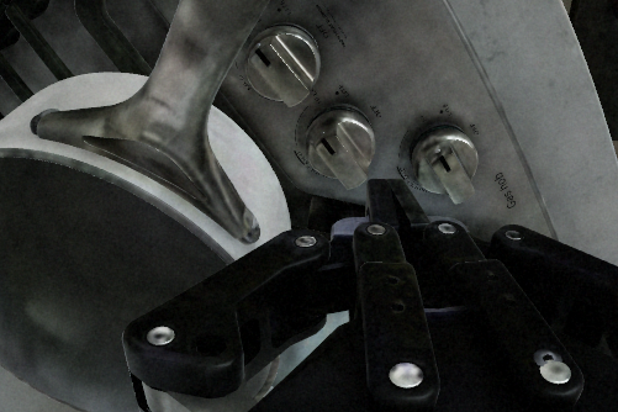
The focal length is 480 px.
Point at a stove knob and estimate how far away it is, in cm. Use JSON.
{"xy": [294, 65], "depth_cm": 25.7}
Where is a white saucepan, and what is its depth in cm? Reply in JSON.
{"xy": [133, 164], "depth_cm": 17.1}
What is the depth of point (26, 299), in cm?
28.4
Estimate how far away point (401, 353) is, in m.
0.07
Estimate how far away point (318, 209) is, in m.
0.34
